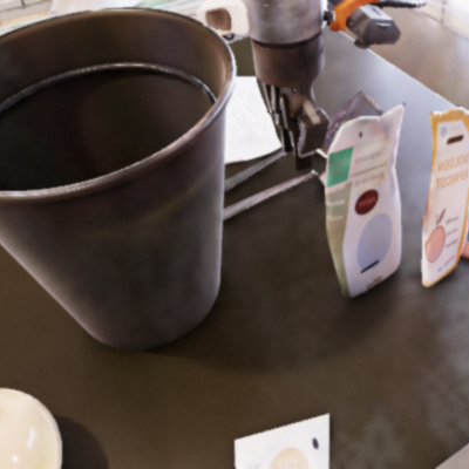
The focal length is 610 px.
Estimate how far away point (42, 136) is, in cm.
63.4
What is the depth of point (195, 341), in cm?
64.0
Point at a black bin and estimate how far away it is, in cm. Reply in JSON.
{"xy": [45, 142], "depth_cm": 63.8}
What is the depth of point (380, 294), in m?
0.657
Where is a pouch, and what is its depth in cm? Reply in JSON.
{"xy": [362, 177], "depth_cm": 56.4}
